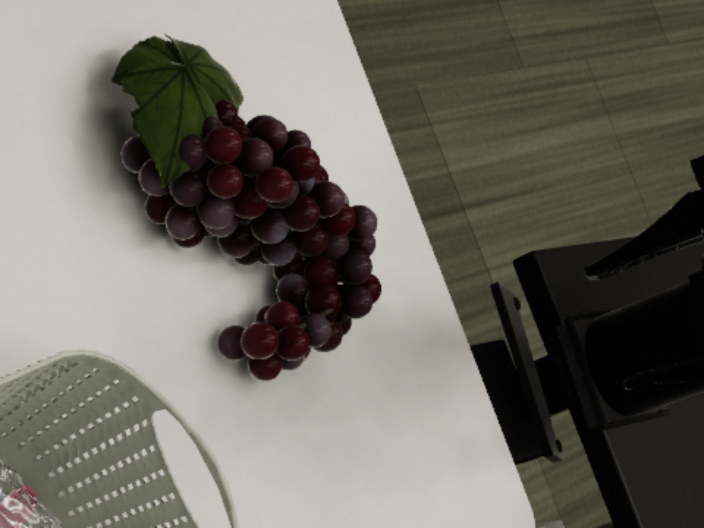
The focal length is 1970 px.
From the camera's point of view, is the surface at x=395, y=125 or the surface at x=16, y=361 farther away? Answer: In this photo, of the surface at x=16, y=361 and the surface at x=395, y=125, the more distant one is the surface at x=395, y=125.
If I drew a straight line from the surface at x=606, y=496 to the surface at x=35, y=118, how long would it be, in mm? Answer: The distance from the surface at x=606, y=496 to the surface at x=35, y=118 is 535 millimeters.
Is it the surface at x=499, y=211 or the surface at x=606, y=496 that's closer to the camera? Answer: The surface at x=499, y=211 and the surface at x=606, y=496 differ in depth, and the closer of them is the surface at x=606, y=496.
